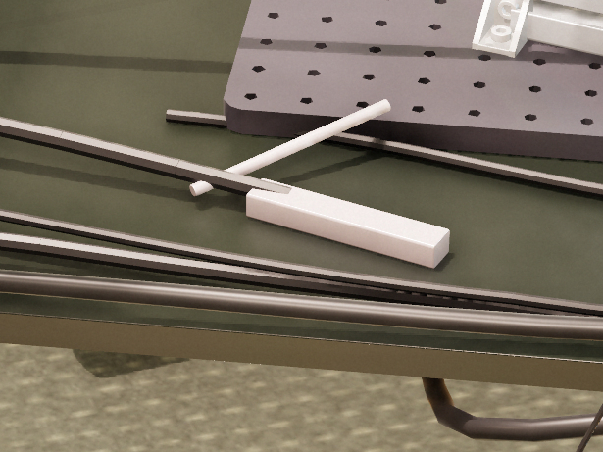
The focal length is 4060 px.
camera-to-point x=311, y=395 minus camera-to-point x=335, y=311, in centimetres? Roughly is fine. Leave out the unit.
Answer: 126
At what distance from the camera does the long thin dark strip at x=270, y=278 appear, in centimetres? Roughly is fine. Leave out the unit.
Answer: 173
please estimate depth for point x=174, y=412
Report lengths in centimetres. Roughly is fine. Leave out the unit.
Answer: 294
